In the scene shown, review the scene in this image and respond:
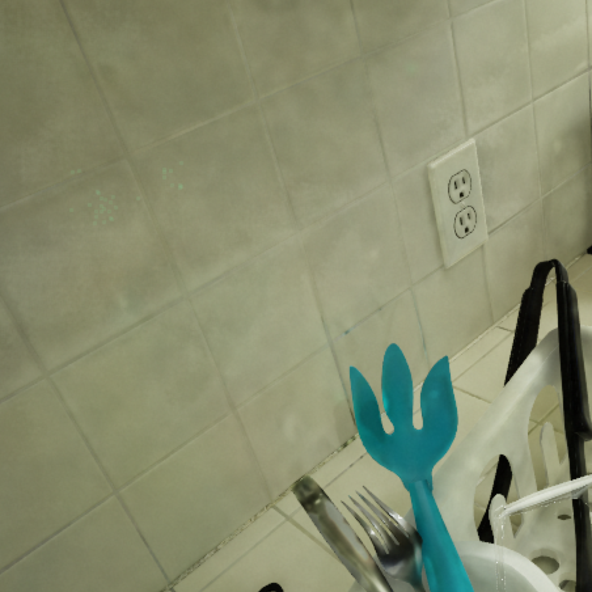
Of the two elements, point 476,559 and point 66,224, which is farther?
point 66,224

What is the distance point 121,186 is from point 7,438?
182mm

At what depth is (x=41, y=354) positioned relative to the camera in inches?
17.32

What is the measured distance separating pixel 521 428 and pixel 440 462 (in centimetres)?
13.8

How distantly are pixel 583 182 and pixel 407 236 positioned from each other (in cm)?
30.7

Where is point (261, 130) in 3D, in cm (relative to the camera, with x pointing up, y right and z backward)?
(12.5, -2.5, -49.9)

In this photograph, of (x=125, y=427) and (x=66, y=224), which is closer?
(x=66, y=224)

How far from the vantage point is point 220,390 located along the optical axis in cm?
53.2

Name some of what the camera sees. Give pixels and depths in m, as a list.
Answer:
- metal utensil [367,575]: 0.352 m
- metal fork [402,559]: 0.356 m

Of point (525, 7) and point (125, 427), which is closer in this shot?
point (125, 427)

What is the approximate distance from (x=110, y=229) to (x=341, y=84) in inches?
8.75

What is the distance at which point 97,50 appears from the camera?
16.48 inches

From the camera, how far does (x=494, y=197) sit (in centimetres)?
68.6

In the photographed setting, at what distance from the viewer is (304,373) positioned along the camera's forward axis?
22.91 inches

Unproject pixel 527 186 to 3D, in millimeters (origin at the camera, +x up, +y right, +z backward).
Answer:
(123, 259, -716)

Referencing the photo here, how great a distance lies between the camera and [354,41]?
532 mm

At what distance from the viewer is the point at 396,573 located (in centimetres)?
35.4

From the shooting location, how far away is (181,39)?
44.8cm
